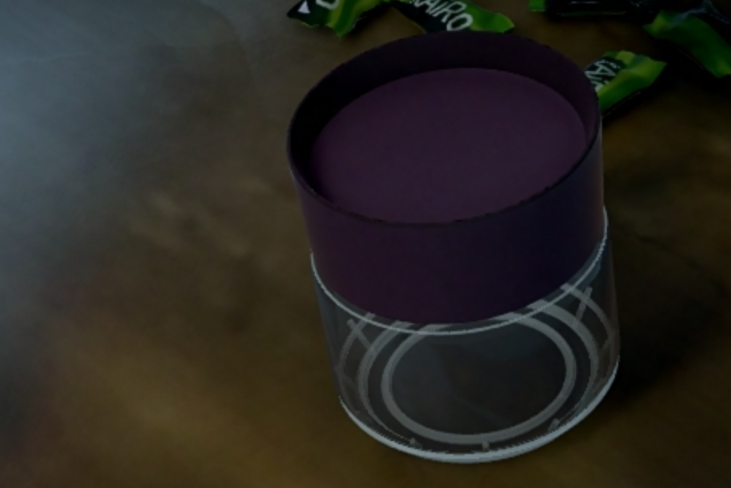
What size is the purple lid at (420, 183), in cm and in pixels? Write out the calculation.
True span ≈ 9.0 cm
Endpoints: (300, 207), (601, 147)
Span in the image = √((601 − 300)² + (207 − 147)²) = 307 px
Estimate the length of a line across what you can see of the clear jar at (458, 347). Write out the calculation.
True span ≈ 8.8 cm
Endpoints: (331, 369), (617, 321)
Span in the image = √((617 − 331)² + (369 − 321)²) = 290 px
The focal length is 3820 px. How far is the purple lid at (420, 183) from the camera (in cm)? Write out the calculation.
Depth = focal length × true span / span in the image = 3820 × 9.0 / 307 = 112.0 cm
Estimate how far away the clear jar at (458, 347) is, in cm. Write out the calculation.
Depth = focal length × true span / span in the image = 3820 × 8.8 / 290 = 115.9 cm
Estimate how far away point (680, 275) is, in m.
1.22
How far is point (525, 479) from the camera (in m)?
1.16
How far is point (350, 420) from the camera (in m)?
1.19
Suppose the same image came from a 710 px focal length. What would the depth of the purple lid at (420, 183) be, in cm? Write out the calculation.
Depth = focal length × true span / span in the image = 710 × 9.0 / 307 = 20.8 cm
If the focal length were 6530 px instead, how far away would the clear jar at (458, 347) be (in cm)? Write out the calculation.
Depth = focal length × true span / span in the image = 6530 × 8.8 / 290 = 198.2 cm
